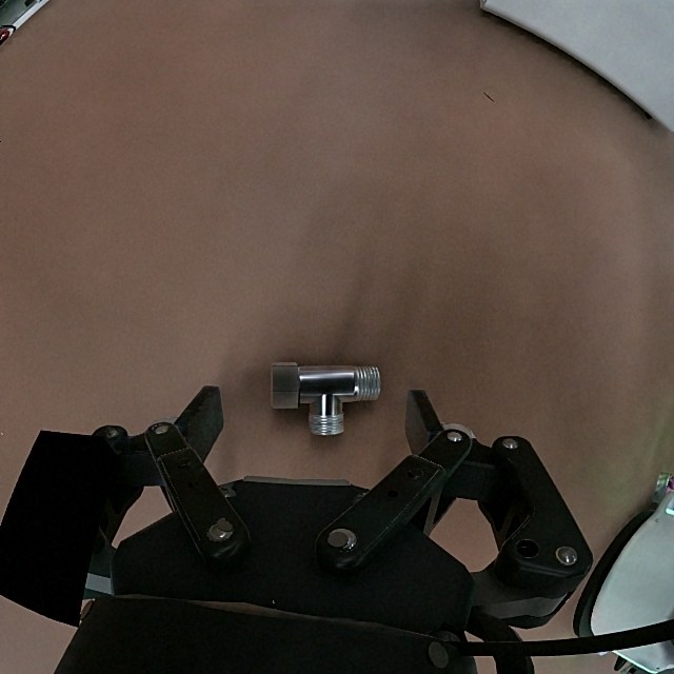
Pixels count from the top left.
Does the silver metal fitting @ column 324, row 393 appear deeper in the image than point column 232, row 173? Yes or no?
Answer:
No
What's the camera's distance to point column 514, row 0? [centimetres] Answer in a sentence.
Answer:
The estimated depth of point column 514, row 0 from the camera is 22.9 centimetres.
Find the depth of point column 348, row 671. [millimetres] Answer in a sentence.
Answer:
The distance from the camera to point column 348, row 671 is 25 millimetres.
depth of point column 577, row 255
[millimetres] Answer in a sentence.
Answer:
The depth of point column 577, row 255 is 236 millimetres.
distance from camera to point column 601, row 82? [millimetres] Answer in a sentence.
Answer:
Along the camera's viewing axis, point column 601, row 82 is 297 millimetres out.
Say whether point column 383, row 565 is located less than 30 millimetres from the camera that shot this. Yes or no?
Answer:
No
